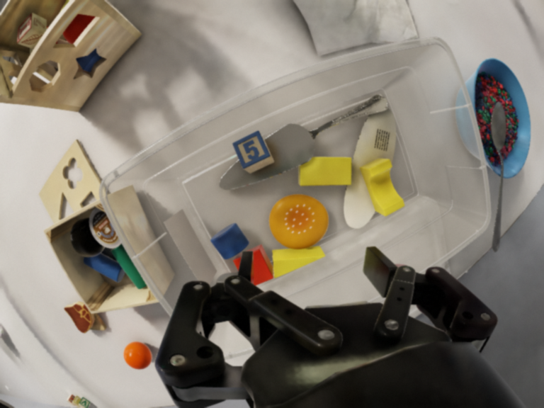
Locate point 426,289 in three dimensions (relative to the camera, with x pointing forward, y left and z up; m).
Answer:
(0.110, -0.088, -0.049)

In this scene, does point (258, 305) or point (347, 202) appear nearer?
point (258, 305)

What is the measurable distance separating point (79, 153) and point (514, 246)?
2.414ft

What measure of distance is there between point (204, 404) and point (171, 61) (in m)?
0.32

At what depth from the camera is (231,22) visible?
22.7 cm

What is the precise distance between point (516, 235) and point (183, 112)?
61.0 cm

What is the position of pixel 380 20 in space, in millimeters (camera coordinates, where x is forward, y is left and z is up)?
(226, -146, 246)

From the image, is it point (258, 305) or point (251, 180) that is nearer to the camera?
point (258, 305)

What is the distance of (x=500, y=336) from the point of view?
181mm

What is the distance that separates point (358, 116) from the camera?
24.6 cm

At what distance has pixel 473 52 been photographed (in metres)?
0.24

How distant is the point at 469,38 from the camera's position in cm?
23.1

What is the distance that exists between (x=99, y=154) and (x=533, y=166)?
80.6 cm

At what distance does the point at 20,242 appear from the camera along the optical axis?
0.28m

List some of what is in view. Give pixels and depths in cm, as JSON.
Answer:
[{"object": "spoon", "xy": [500, 134], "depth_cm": 22.0}, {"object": "yellow wedge", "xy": [285, 261], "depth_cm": 26.0}, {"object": "flat beige slab", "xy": [377, 132], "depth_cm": 25.9}, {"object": "yellow block", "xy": [377, 176], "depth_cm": 25.1}, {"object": "blue bowl", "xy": [491, 64], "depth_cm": 19.1}, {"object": "cake server", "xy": [281, 144], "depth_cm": 25.3}]

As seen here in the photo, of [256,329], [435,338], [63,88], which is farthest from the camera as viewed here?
[63,88]

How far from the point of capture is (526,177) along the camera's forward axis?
290mm

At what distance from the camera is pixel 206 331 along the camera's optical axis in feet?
0.34
